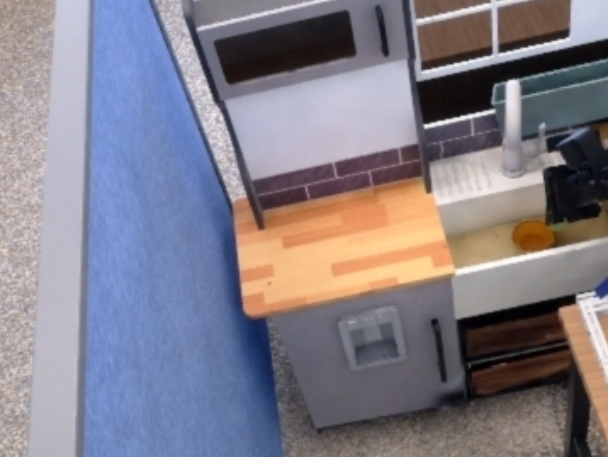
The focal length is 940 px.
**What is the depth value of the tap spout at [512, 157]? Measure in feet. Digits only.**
5.3

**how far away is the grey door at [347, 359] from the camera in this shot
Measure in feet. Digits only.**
6.2

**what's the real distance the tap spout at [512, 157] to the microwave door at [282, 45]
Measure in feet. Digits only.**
1.4

